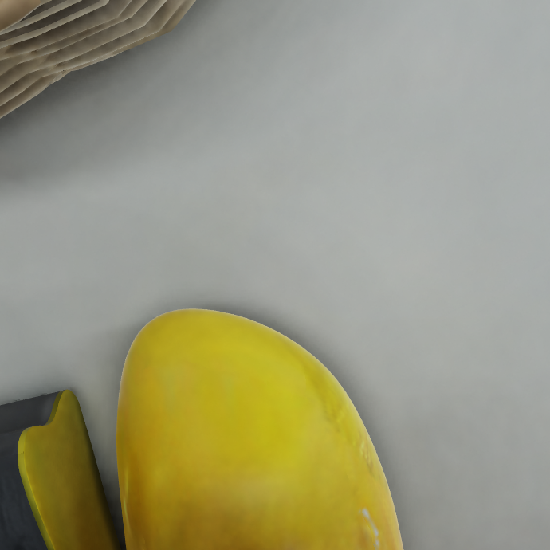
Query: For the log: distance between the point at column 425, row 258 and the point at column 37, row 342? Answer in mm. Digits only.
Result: 83
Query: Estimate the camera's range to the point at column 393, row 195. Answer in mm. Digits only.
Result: 196
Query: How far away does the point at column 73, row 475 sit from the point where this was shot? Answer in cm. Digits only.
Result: 19.8
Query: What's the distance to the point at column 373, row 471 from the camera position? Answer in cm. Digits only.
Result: 17.9
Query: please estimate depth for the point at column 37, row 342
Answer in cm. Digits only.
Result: 20.8
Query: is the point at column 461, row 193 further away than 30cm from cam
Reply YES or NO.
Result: NO
